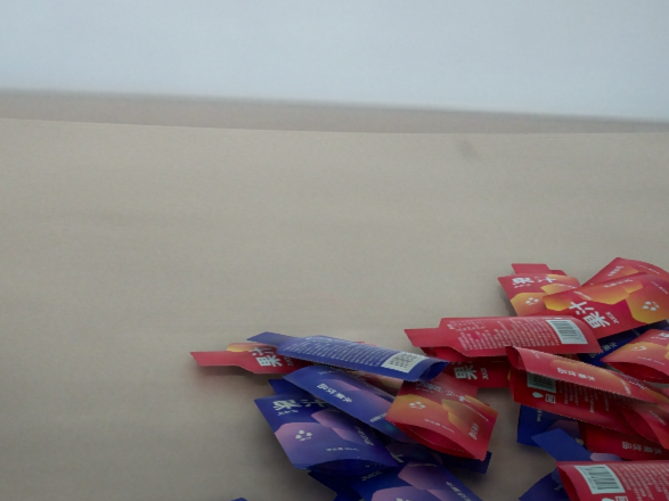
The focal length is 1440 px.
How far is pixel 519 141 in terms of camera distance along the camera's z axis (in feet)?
5.217

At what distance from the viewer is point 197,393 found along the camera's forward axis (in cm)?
95.6

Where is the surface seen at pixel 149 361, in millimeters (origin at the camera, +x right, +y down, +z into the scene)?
(-126, 76, 987)

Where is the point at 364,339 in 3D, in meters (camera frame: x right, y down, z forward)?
(0.022, 0.066, 1.070)

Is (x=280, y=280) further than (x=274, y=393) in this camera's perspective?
Yes

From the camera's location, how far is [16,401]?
2.988 ft

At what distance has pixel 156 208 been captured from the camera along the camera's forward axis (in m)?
1.245

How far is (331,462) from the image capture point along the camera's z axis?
2.794 ft

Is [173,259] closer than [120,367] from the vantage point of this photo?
No

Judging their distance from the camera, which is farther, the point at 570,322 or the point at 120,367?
the point at 570,322

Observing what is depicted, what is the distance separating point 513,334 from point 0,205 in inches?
17.75

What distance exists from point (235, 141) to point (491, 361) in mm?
494

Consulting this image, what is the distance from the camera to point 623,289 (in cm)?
111.4

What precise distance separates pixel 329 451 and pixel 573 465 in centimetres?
14.6

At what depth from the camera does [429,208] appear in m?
1.350

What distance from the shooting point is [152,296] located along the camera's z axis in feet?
3.552

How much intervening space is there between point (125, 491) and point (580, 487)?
0.262m
